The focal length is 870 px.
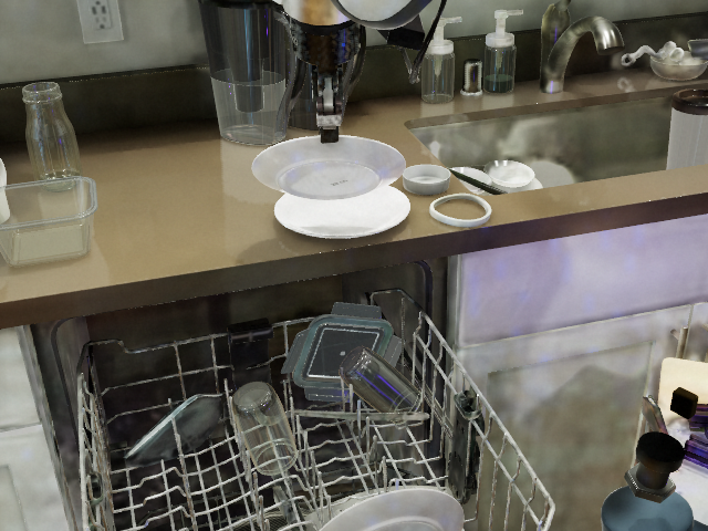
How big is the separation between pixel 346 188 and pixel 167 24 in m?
0.664

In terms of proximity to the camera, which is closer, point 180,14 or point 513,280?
point 513,280

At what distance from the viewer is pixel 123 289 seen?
3.744 ft

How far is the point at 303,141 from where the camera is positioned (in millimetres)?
1042

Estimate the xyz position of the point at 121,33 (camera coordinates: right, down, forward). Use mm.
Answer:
(-429, -427, 1597)

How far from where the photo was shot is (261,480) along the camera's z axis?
6.265ft

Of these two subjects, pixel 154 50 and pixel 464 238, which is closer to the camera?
pixel 464 238

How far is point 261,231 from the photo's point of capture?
125.8cm

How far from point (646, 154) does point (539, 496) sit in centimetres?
77.1

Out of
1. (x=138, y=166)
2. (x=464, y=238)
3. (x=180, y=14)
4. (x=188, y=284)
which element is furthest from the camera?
(x=180, y=14)

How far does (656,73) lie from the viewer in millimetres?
1844

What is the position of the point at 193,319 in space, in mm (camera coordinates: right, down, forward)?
(-349, 116, 1881)

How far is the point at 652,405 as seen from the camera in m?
1.114

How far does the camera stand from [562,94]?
1.770 metres

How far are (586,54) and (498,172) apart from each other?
1.416ft

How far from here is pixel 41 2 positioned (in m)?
1.540

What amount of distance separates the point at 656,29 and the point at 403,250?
100.7cm
